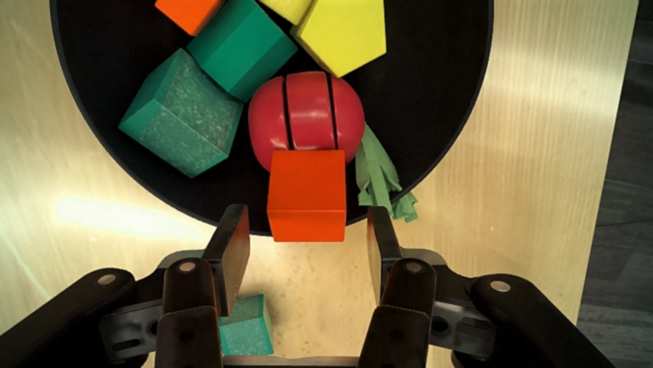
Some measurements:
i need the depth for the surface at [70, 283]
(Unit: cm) It's roughly 26.0 cm from the lens.
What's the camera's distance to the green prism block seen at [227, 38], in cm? About 17.9 cm from the camera.
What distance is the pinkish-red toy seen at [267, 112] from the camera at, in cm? About 18.3 cm from the camera.
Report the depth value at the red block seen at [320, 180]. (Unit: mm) Its depth is about 173 mm.
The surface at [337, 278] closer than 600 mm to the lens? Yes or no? yes
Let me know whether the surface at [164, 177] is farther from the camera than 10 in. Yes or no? no
